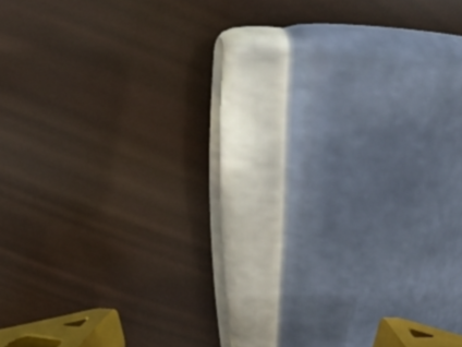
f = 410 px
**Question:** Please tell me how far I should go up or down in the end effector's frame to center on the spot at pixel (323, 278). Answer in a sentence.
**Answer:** According to the wrist camera, the spot at pixel (323, 278) sits relative to the claw's center line at 0.007 metres up.

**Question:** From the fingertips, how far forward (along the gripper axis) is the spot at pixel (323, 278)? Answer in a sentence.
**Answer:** In the pointing direction, the distance still to close between the jaws and the spot at pixel (323, 278) is 0.011 metres.

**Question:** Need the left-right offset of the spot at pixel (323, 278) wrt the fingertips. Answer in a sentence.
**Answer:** The horizontal offset in the image from the tool tip to the spot at pixel (323, 278) is 0.019 metres to the right.

